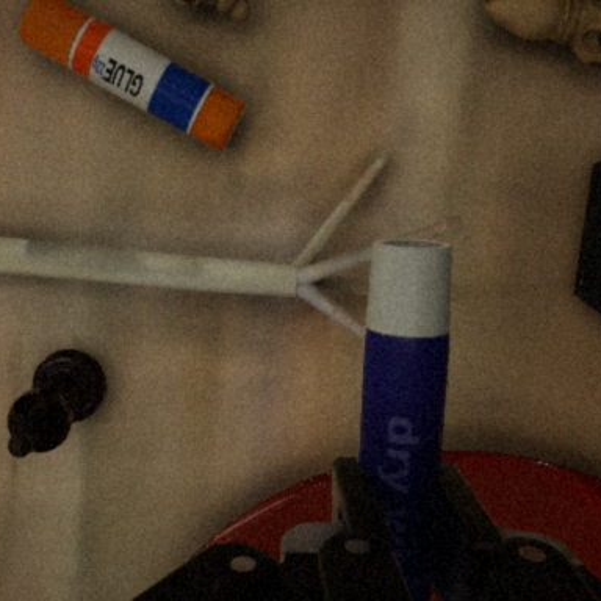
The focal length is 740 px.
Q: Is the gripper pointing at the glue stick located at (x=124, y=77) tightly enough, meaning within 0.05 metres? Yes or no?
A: no
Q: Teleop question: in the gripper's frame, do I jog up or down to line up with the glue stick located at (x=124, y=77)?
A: up
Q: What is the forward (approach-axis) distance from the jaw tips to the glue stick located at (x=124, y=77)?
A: 0.111 metres
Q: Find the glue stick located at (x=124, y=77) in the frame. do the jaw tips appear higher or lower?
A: lower
